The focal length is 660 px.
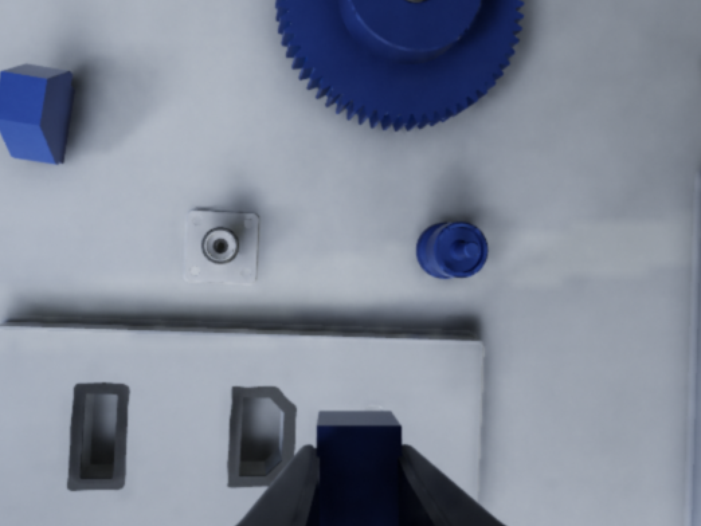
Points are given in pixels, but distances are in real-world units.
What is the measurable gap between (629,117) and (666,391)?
0.250 ft

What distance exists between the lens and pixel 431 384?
0.536 ft

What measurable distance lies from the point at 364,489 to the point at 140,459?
0.079m

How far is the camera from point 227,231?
0.481 ft

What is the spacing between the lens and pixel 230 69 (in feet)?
0.535

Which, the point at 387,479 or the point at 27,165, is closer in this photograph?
the point at 387,479

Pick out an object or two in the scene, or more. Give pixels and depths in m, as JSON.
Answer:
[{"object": "small blue block", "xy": [40, 102], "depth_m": 0.131}]

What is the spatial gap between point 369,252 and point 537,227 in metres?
0.046

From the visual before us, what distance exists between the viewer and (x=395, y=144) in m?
0.170

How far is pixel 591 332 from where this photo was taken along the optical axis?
180 mm

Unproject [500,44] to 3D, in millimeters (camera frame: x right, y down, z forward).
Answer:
(38, -55, 165)

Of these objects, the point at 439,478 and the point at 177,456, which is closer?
the point at 439,478

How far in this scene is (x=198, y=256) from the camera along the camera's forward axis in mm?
160

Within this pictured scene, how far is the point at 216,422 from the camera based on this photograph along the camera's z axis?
155mm

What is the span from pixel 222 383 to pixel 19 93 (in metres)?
0.077

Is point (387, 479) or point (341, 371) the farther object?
point (341, 371)

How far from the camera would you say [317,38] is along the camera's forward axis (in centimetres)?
15.7

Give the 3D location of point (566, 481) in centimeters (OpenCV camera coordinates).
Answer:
(5.8, 5.8, 17.9)
